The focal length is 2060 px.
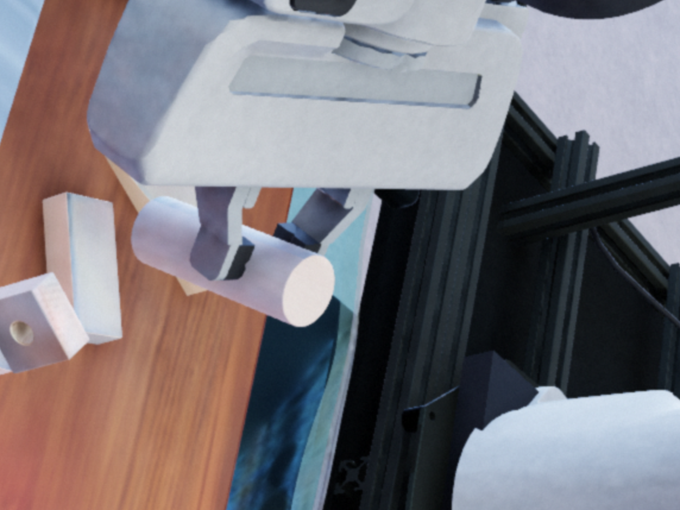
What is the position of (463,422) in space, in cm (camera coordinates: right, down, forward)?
(6.3, 8.6, 106.2)

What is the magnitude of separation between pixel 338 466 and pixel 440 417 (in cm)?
6.1

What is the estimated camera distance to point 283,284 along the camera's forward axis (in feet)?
2.62

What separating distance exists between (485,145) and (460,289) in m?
0.28

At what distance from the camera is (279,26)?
72.4 centimetres

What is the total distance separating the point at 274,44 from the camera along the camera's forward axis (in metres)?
0.73

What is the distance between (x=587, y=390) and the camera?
1.31 meters

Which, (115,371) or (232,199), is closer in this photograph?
(232,199)

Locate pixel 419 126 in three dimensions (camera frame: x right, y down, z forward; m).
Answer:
(0.032, -0.051, 0.825)

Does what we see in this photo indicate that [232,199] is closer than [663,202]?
Yes

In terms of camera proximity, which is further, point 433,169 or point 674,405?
point 674,405

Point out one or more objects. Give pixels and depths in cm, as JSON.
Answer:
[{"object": "long wooden cylinder", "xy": [283, 293], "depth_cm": 79.9}, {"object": "small wooden block", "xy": [23, 312], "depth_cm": 74.3}]

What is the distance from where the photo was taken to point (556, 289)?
4.030 ft

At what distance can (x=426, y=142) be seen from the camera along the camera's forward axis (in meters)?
0.83

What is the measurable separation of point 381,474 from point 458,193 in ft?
0.61

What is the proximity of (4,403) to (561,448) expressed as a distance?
0.31 meters

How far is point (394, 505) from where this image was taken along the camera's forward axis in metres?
1.04

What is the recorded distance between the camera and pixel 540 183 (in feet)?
4.32
